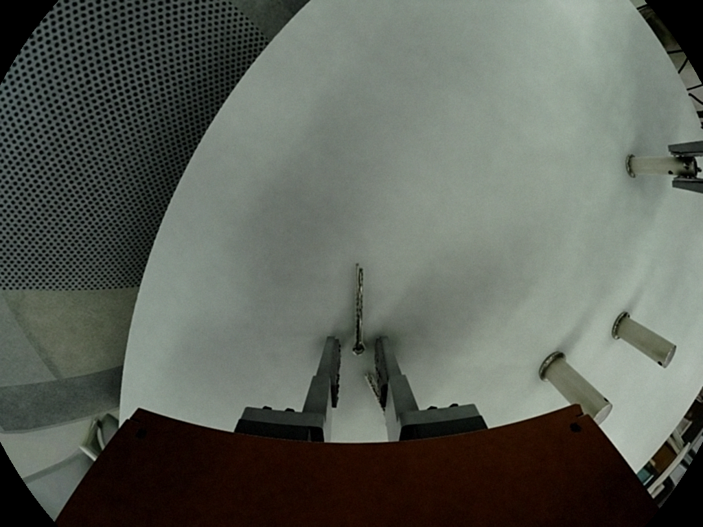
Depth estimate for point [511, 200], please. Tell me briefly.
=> Approximately 13.1 cm.
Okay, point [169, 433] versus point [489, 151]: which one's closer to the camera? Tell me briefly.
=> Looks like point [169, 433].
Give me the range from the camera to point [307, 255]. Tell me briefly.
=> Close to 13.9 cm.
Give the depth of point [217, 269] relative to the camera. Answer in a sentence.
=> That's 14.1 cm.
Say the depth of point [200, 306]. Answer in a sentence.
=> That's 14.7 cm.
